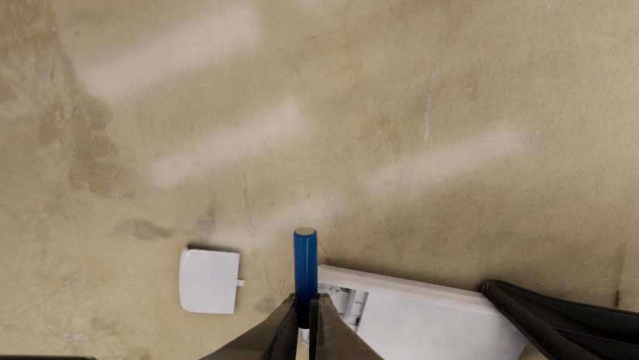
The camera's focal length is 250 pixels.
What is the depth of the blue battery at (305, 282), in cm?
10.9
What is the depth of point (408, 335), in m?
0.149
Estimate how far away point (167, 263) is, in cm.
16.1
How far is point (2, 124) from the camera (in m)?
0.137
